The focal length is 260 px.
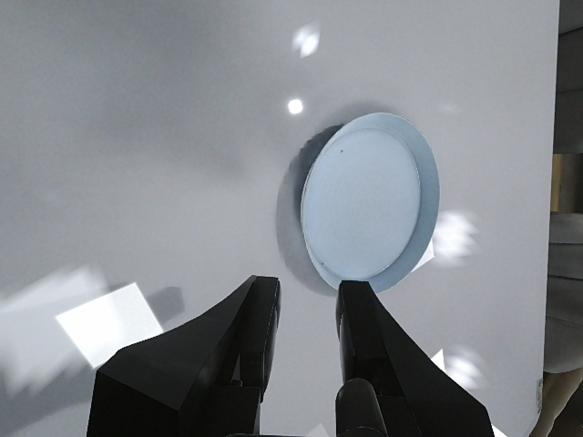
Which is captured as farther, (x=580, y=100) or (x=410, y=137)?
(x=580, y=100)

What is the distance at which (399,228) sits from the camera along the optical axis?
11.43 inches

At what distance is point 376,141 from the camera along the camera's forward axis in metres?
0.254

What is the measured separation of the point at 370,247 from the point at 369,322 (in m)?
0.197

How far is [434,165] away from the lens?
27.3 centimetres

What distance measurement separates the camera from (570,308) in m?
0.651

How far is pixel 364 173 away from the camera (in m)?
0.254

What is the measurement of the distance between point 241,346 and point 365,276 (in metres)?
0.226

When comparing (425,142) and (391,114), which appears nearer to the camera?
(391,114)

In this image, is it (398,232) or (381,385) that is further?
(398,232)

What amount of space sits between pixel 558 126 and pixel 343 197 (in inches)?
26.76

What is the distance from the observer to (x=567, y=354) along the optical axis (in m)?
0.634

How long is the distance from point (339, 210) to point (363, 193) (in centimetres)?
3.3

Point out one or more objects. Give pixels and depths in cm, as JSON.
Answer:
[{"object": "light blue plate", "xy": [392, 218], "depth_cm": 28.2}]

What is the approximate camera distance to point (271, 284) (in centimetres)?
11.0

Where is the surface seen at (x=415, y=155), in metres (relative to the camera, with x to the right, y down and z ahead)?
(0.139, -0.070, 0.276)

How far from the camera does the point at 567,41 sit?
0.539m

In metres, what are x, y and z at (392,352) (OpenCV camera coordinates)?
(0.030, 0.039, 0.074)
